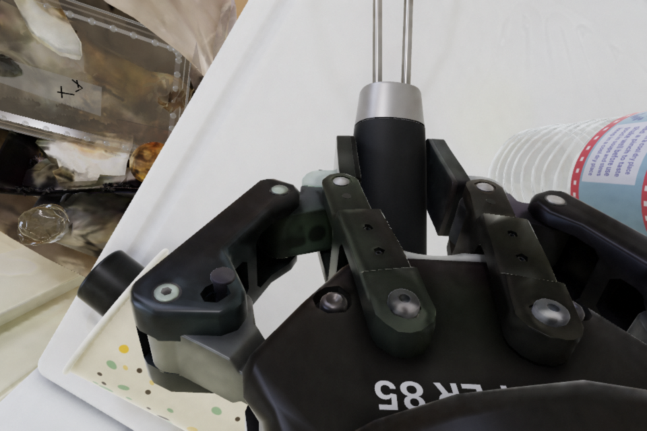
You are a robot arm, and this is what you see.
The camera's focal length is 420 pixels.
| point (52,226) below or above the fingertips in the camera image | below |
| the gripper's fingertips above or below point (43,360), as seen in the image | above |
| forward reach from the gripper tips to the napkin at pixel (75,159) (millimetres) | 272 |
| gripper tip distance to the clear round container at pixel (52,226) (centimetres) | 38.0 |
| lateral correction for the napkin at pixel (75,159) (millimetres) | 298 to the left |
